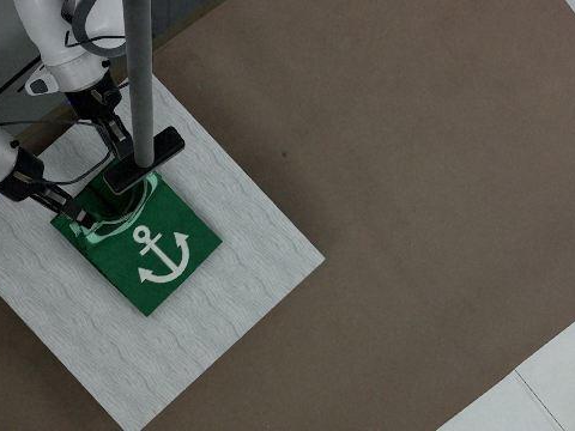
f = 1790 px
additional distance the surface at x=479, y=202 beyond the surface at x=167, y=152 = 0.94 m
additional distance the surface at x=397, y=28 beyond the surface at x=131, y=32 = 1.58 m
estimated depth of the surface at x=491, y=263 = 2.98 m
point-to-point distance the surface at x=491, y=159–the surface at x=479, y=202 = 0.08 m
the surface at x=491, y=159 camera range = 3.01 m
